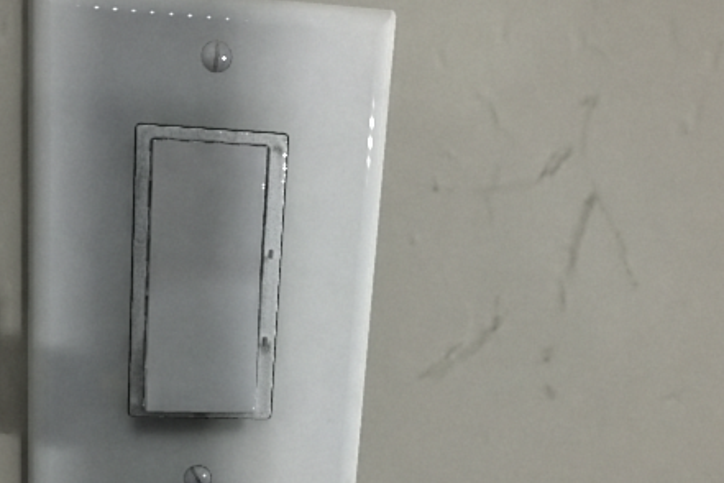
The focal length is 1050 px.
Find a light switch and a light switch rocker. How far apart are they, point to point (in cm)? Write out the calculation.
Light switch: at (324, 191), depth ≈ 23.9 cm
Light switch rocker: at (210, 220), depth ≈ 23.4 cm
Offset in the image plane ≈ 2.6 cm
Depth offset = 23.9 − 23.4 = 0.5 cm
Total distance = √(offset in the image plane² + depth offset²) = √(2.6² + 0.5²) = 2.6 cm
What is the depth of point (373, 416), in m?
0.263
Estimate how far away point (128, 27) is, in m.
0.222
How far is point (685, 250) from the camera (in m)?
0.266
